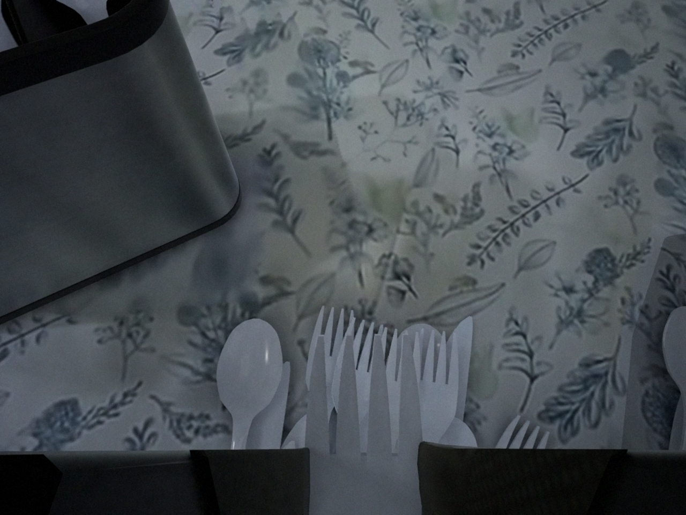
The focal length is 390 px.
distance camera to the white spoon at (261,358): 20 centimeters
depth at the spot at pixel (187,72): 14 centimeters
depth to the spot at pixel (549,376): 21 centimeters
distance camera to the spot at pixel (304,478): 6 centimeters
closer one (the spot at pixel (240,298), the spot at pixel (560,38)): the spot at pixel (240,298)
